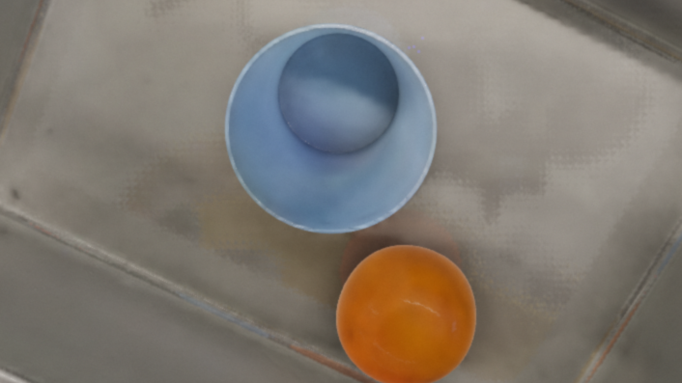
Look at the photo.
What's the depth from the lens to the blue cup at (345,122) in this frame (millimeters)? 251 millimeters
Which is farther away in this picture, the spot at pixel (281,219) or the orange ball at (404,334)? the orange ball at (404,334)
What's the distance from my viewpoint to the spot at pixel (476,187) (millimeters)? 256 millimeters
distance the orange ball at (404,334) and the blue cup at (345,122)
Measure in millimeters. 68 millimeters
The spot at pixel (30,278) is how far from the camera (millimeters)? 239 millimeters
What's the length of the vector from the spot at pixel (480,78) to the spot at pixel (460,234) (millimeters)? 50 millimeters
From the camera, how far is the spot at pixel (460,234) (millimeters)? 260 millimeters
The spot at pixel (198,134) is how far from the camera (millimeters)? 254 millimeters
